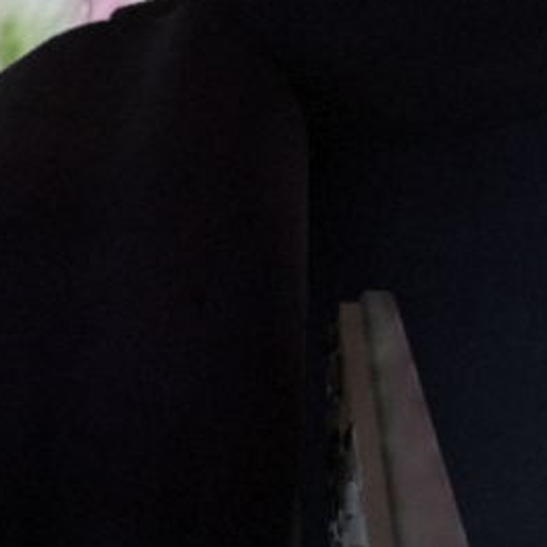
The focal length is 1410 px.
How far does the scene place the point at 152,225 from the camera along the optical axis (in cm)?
12.4

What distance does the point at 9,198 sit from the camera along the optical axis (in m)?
0.126

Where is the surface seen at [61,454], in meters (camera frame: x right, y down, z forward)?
(-0.017, 0.015, 0.115)

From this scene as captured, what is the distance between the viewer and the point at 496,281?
0.184 metres

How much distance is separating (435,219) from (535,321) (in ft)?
0.081

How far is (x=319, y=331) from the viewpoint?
0.585ft

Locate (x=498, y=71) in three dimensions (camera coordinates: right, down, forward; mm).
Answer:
(27, -24, 167)

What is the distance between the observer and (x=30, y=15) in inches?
47.86

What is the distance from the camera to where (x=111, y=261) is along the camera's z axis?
0.122 meters

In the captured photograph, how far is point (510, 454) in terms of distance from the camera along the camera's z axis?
0.676 ft

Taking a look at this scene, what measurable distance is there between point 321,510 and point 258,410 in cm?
7.2

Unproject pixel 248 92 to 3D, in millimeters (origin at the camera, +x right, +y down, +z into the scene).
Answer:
(-3, -19, 150)

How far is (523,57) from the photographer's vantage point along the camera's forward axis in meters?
0.168

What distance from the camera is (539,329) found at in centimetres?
19.1
